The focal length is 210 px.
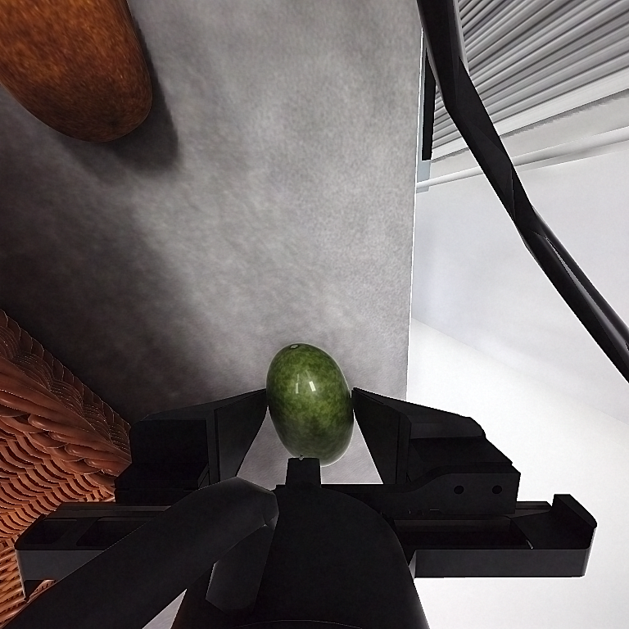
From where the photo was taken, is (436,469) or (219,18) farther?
(219,18)

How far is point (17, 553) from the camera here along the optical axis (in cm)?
6.2

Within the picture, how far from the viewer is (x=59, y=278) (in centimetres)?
12.2

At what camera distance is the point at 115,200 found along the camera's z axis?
0.118 metres

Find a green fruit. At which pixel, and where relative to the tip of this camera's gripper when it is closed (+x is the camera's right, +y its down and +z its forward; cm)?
(324, 431), offset (0.9, 0.9, -3.5)

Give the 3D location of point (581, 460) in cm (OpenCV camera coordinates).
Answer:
(53.6, 29.3, 42.9)

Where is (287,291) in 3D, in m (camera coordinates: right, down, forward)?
(-0.022, -0.018, 0.168)

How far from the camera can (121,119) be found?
0.091 metres

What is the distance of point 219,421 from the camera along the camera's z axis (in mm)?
89

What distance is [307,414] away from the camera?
12.1 cm

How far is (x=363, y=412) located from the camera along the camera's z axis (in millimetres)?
128

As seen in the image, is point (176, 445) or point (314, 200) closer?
point (176, 445)

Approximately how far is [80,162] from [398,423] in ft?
0.649

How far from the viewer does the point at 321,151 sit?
0.467 feet

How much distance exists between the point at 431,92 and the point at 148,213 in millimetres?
1242

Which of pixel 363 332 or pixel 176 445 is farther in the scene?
pixel 363 332

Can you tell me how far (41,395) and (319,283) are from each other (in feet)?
0.511

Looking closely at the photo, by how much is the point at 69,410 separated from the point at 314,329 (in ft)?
0.479
